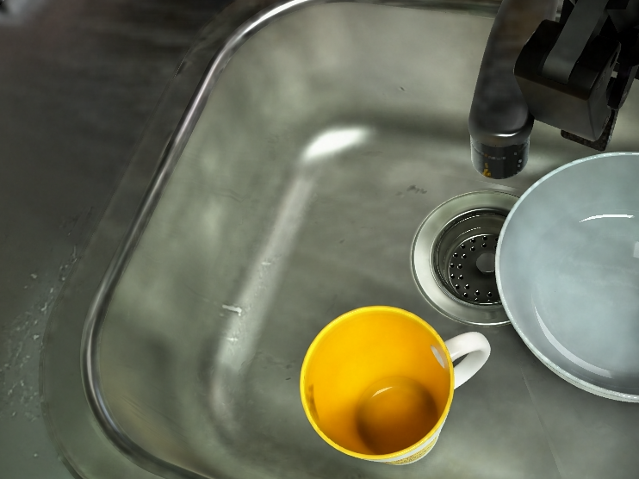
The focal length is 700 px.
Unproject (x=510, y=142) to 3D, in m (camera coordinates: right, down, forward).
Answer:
(0.074, -0.038, 0.272)

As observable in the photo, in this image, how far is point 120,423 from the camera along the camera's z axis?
1.343ft

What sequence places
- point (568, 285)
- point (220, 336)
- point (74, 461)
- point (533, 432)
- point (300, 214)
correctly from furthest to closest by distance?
1. point (300, 214)
2. point (220, 336)
3. point (568, 285)
4. point (533, 432)
5. point (74, 461)

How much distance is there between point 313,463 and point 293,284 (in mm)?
145

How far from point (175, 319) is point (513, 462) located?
262 millimetres

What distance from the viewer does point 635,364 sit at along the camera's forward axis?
0.485 meters

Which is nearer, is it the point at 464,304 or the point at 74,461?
the point at 74,461

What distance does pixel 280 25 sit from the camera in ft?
1.724

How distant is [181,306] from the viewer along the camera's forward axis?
20.55 inches

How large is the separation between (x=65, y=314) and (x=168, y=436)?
0.108 m

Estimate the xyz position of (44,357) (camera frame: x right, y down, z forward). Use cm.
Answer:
(-16.9, 7.3, 42.8)

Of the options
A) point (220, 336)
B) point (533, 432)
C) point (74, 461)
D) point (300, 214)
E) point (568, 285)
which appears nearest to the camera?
point (74, 461)

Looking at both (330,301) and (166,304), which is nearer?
(166,304)

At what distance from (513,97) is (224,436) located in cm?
35.6

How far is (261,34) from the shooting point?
1.714 ft

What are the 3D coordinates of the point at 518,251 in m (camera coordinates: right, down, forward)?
(0.148, 0.009, 0.519)

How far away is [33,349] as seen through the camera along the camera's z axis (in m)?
0.436

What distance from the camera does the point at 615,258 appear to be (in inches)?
20.47

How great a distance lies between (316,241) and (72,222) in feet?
0.669

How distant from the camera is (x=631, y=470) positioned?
1.521 ft

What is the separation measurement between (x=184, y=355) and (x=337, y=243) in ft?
0.508

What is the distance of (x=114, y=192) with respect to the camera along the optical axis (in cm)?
47.6

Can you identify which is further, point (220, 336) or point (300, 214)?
point (300, 214)
